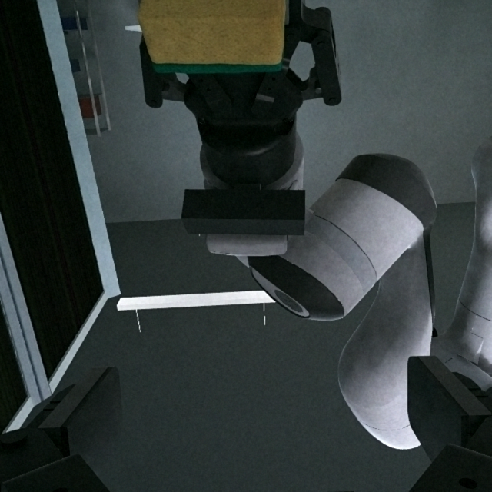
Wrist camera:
What is the fingertip distance to the spot at pixel (235, 126) (centimeters)? No need to be exact. Answer in JSON.
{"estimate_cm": 24}

Along the direction of approach, how far does the spot at pixel (232, 131) lie ahead of the tips (centimeters)? No need to be exact. Answer in JSON.
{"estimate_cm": 21}

For alignment with the spot at pixel (232, 131), how should the TCP move across and up or down in its own frame (centimeters)? No need to be exact. Answer in JSON. Positive means left and up.
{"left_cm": 2, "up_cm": 10}

